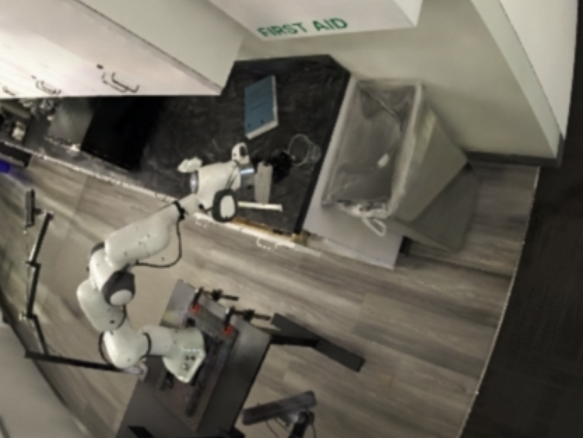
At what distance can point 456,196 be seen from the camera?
77.21 inches

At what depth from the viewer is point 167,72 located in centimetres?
127.2

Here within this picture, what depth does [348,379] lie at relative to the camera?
229.7cm

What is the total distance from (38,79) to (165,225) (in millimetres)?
1229

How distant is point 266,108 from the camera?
1.856 metres

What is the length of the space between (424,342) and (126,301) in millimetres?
1359

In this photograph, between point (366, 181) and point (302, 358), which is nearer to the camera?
point (366, 181)

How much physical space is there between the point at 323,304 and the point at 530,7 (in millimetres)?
1723

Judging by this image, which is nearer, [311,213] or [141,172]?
[311,213]

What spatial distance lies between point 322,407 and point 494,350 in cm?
90.6

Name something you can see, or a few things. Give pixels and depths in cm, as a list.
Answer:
- lined trash bin [366,192]: 182.7 cm
- kitchen cabinet [151,69]: 129.0 cm
- blue book [260,91]: 190.8 cm

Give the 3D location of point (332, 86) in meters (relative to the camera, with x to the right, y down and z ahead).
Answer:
(0.149, -0.476, 1.702)

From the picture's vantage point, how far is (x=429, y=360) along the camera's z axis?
2069 millimetres

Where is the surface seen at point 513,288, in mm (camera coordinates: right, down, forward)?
(940, 317, 1915)

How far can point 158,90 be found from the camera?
1503mm

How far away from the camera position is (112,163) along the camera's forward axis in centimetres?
230.4

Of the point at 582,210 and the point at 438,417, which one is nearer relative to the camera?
the point at 582,210

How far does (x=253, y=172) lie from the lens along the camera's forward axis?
1.419 m
